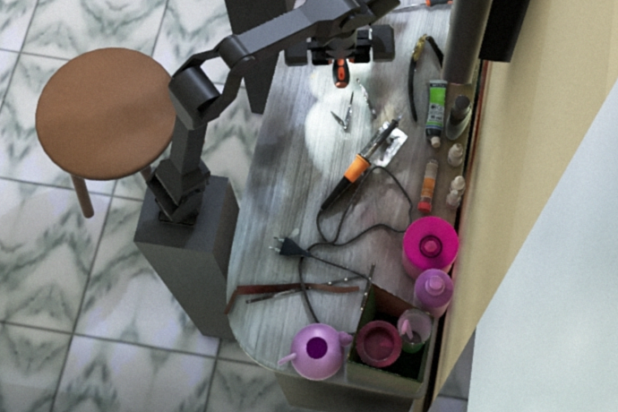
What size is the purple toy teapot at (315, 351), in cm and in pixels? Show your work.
True size ≈ 8.9 cm
Opposite edges: (303, 376), (328, 325)
Size in the image = √((328 − 303)² + (376 − 325)²) = 57 px
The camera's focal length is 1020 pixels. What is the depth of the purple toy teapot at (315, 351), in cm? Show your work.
Depth = focal length × true size ÷ size in the image = 1020 × 8.9 ÷ 57 = 159.3 cm
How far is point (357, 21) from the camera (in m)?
1.56
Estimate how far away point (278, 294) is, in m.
1.74
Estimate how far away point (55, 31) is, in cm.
292.6
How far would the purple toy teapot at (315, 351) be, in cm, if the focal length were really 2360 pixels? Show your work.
Depth = focal length × true size ÷ size in the image = 2360 × 8.9 ÷ 57 = 368.5 cm
